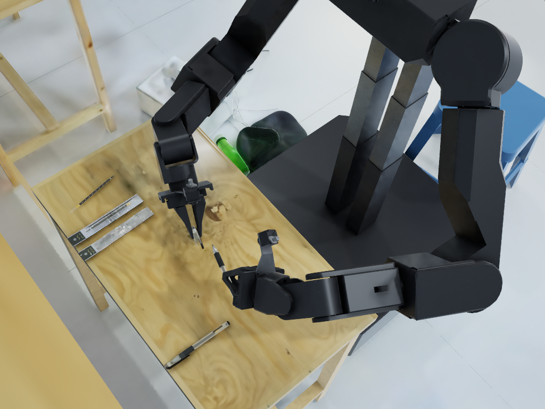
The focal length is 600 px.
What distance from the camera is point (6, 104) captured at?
230.5 centimetres

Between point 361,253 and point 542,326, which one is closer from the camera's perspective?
point 361,253

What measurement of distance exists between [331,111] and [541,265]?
954 millimetres

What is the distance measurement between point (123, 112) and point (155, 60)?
0.289 metres

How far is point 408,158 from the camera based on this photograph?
1995mm

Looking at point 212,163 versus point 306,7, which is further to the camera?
point 306,7

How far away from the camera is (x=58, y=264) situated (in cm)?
198.7

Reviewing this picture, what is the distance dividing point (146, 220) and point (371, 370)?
94.4cm

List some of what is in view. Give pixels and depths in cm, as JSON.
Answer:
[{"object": "clear pen", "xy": [201, 341], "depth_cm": 116.3}, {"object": "empty refill packet", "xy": [102, 245], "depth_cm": 125.9}]

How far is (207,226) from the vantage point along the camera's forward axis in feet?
4.270

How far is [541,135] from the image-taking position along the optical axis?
7.844 feet

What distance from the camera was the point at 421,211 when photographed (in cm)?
189.3

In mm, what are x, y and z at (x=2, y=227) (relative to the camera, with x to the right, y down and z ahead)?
(-911, 76, 2043)

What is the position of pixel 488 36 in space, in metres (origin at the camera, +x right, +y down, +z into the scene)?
(0.330, -0.257, 0.925)

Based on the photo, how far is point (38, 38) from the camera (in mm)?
2487

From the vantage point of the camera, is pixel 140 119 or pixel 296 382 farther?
pixel 140 119

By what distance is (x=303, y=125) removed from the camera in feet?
7.682

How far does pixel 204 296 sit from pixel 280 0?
60.7 centimetres
